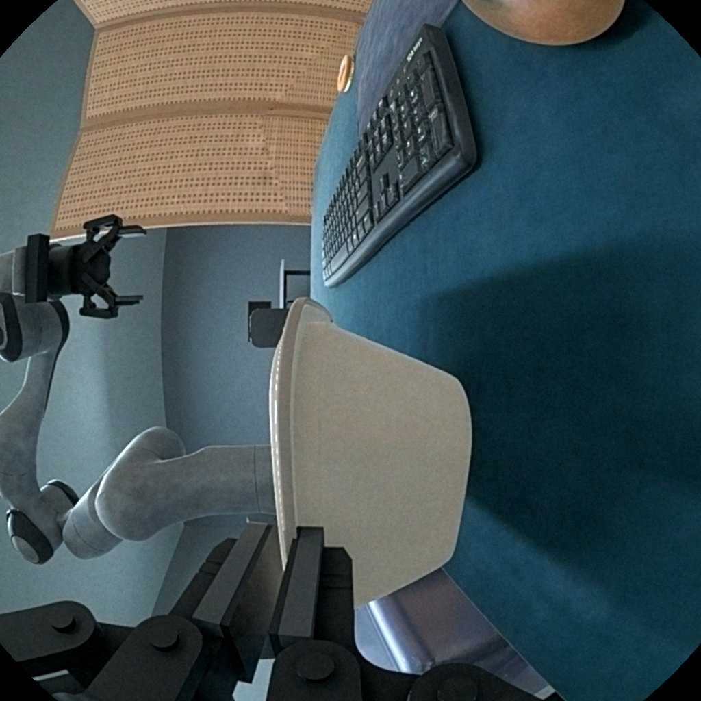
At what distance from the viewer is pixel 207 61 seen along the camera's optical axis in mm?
726

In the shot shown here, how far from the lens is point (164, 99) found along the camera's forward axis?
2.501 feet

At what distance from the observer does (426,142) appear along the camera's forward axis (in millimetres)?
171

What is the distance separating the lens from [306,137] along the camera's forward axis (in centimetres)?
93.0

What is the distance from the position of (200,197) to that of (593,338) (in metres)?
1.059

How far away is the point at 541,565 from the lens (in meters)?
0.106

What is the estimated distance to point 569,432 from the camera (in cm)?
10.6

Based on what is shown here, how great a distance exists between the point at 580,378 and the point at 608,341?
0.066 feet

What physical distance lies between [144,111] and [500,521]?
1.449 metres

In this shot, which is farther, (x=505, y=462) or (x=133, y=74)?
(x=133, y=74)

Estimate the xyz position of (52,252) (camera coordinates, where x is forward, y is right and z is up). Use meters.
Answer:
(0.289, -0.425, 0.140)

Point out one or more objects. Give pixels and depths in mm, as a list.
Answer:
- black keyboard [420, 101]: 169 mm

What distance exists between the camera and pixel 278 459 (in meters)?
0.061

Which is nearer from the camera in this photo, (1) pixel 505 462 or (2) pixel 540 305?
(2) pixel 540 305

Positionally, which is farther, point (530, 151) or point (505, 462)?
point (505, 462)

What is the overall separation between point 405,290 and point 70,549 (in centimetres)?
72.6

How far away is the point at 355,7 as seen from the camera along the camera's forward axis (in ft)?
2.198

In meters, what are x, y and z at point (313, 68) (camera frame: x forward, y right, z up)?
(0.839, -0.139, 1.053)
